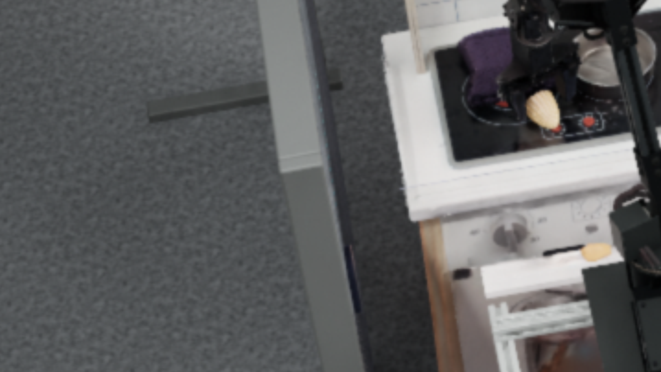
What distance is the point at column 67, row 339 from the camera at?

Roughly 14ft.

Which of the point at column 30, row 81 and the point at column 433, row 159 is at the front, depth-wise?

The point at column 433, row 159.

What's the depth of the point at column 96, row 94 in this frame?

Roughly 15ft.

